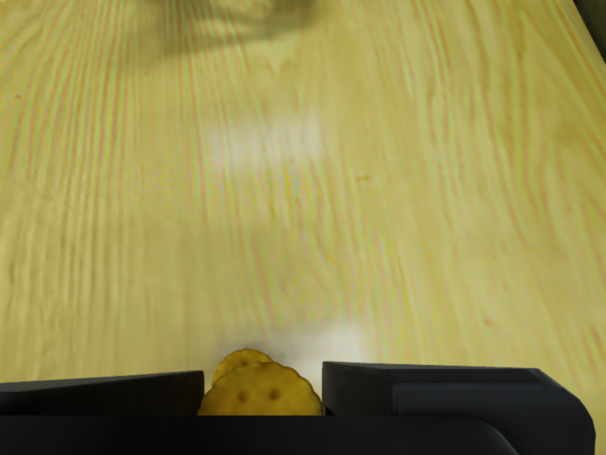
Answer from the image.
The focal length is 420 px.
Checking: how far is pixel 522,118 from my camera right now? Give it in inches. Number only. 11
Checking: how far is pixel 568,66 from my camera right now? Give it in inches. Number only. 12
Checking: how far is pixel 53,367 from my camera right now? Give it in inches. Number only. 8
